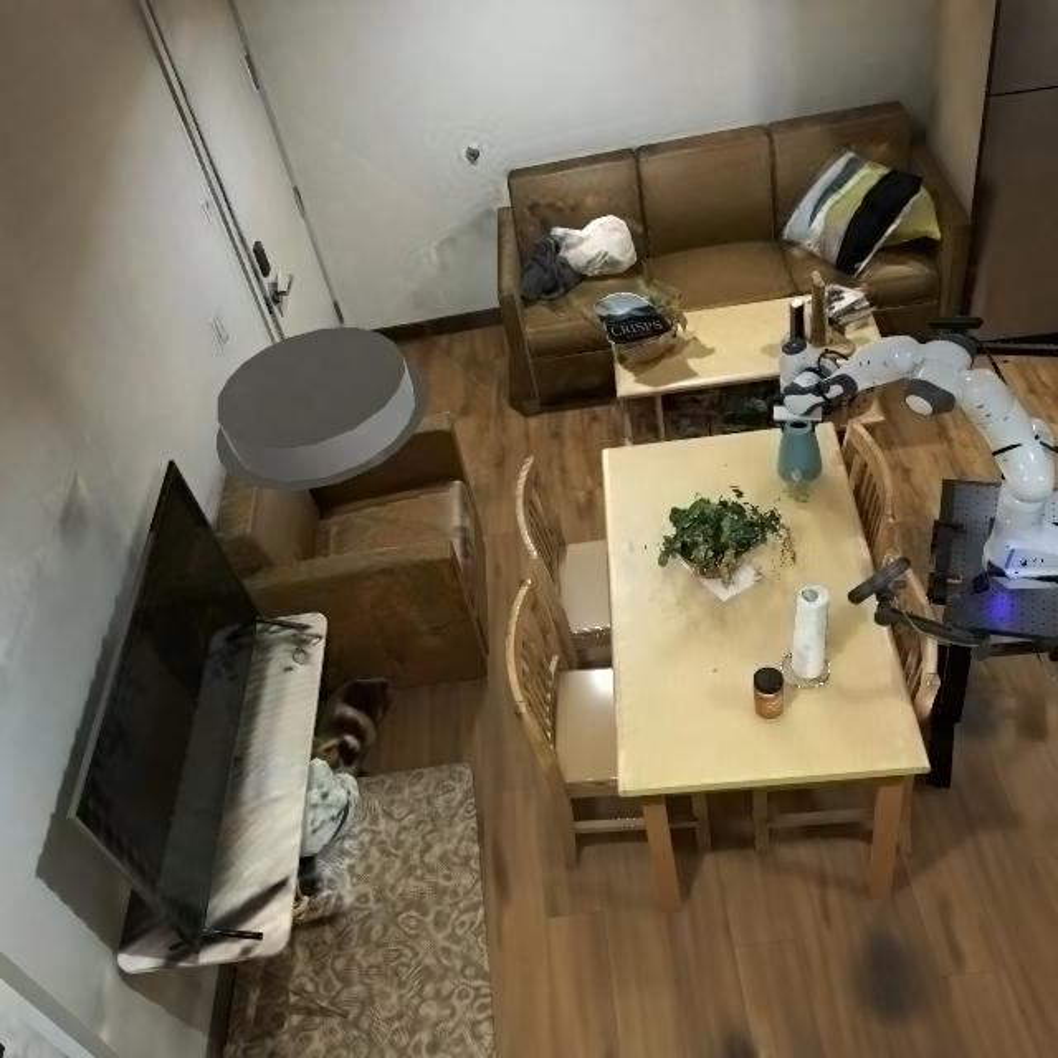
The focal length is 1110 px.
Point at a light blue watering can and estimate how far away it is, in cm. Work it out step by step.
Position in the image: (799, 443)
Opposite edges: (779, 452), (819, 452)
Span in pixels = 819 − 779 = 40 px
Physical span ≈ 11.8 cm
Depth = focal length × physical span / span in pixels = 1110 × 11.8 / 40 = 327.4 cm
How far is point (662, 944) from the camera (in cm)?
324.0
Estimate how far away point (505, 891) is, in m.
3.442
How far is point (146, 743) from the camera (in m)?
2.533
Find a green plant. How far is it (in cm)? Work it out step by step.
Position in the image: (716, 536)
Opposite edges: (722, 580), (738, 502)
Span in pixels = √((738 − 722)² + (580 − 502)²) = 80 px
Physical span ≈ 22.4 cm
Depth = focal length × physical span / span in pixels = 1110 × 22.4 / 80 = 310.8 cm
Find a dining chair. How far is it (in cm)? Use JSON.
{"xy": [589, 748], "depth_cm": 323.6}
